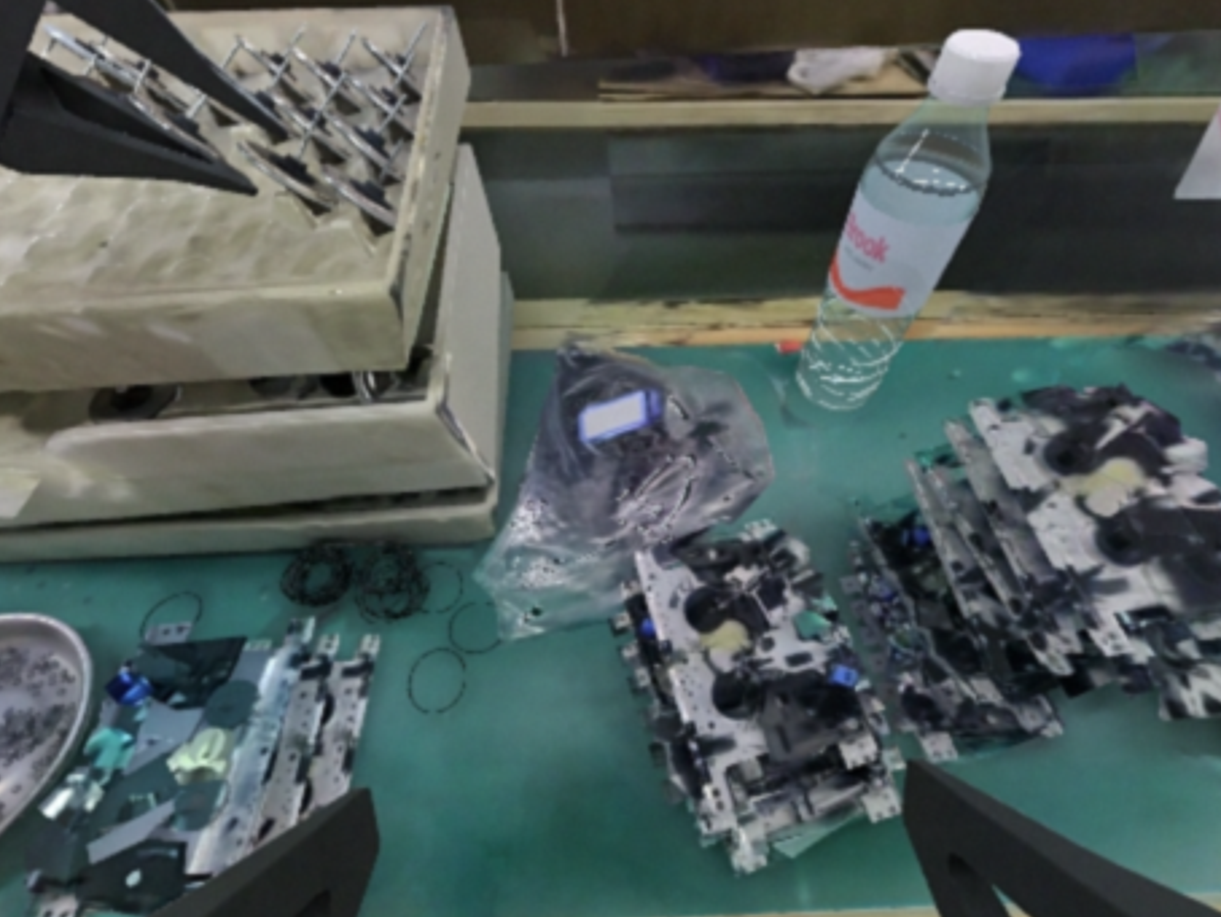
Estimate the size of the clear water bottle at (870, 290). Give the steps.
True size ≈ 18.9 cm
Endpoints: (814, 403), (962, 106)
Size in the image = √((962 - 814)² + (403 - 106)²) = 332 px
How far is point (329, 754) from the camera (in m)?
0.274
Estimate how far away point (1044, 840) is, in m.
0.069
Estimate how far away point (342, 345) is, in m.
0.202
